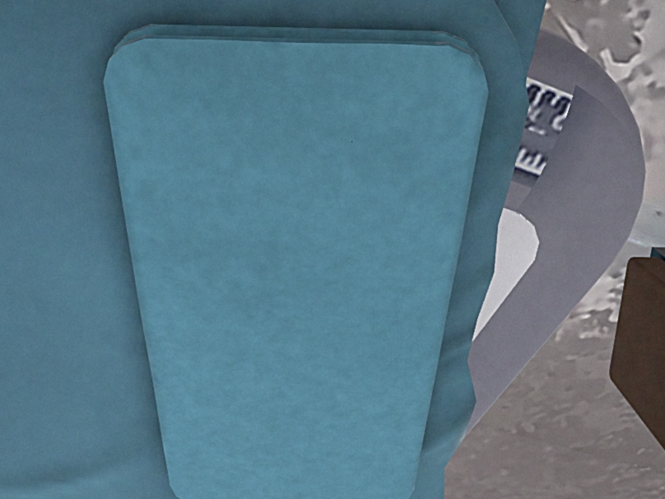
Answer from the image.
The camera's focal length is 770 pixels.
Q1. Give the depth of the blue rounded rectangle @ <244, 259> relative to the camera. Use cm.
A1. 13.4 centimeters

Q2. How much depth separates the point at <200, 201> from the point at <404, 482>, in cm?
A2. 5.2 centimeters

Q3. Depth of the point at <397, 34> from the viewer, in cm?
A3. 11.5 centimeters

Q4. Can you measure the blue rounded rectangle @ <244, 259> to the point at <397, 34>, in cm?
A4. 4.6 centimeters

